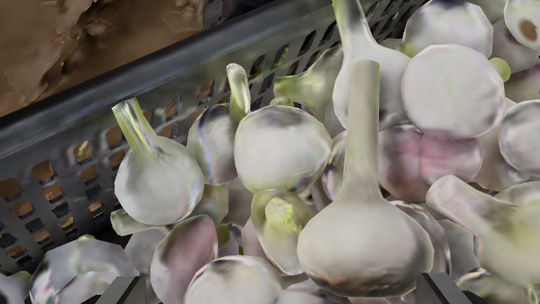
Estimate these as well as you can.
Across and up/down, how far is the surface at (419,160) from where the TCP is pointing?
right: 60 mm and up: 24 mm
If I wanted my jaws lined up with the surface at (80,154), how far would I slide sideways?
left: 180 mm
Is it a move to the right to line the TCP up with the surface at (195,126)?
no
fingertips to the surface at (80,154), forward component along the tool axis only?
338 mm
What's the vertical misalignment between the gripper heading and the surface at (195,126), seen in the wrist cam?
up: 34 mm
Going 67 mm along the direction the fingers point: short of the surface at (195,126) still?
yes
